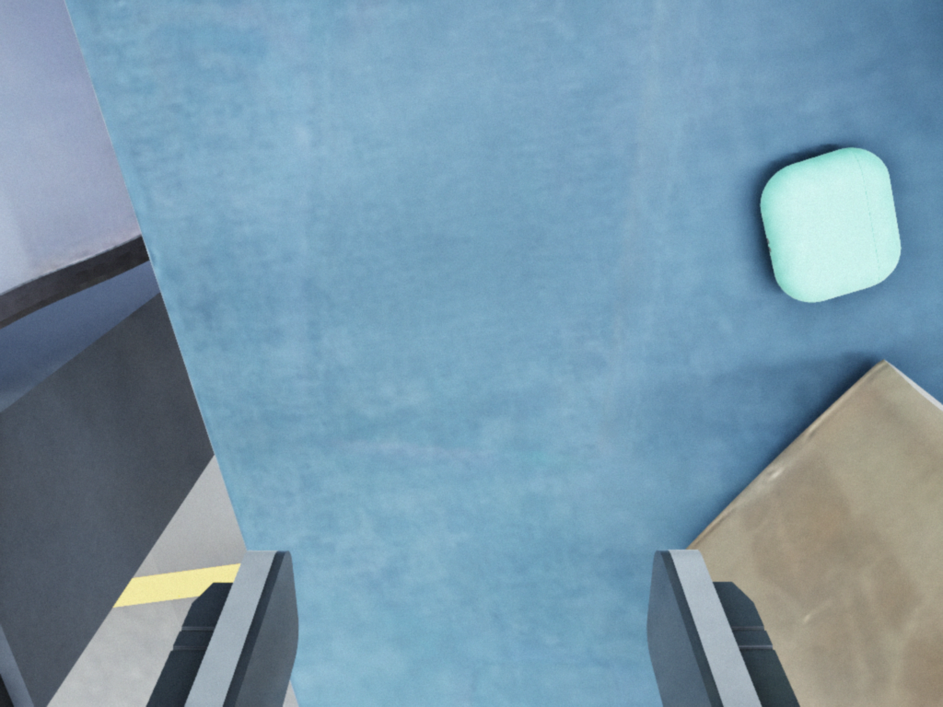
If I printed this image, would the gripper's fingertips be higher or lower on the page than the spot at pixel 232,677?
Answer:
Higher.
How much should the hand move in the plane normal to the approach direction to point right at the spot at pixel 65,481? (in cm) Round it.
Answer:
22cm left / 16cm down.
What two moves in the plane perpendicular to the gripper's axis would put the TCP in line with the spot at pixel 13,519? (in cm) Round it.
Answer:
22cm left / 15cm down.
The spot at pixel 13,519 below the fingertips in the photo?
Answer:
No.
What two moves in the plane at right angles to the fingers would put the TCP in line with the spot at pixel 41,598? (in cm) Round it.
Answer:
22cm left / 20cm down.
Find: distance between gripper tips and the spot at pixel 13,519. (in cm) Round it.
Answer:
Approximately 36cm.
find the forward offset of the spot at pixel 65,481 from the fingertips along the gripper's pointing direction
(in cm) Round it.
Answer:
Approximately 28cm.
